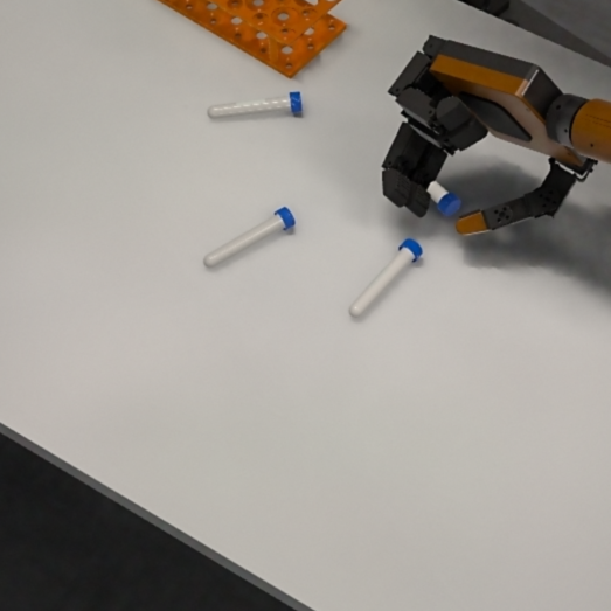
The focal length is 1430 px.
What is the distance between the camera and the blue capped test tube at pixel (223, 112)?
1.50 metres.
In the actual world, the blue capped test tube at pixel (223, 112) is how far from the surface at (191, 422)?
0.37 metres.
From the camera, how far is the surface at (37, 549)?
2.05 metres.
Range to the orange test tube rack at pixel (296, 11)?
1.53 metres.
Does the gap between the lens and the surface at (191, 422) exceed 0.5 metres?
Yes.
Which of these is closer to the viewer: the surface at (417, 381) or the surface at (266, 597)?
The surface at (417, 381).
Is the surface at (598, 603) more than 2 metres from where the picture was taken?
No.
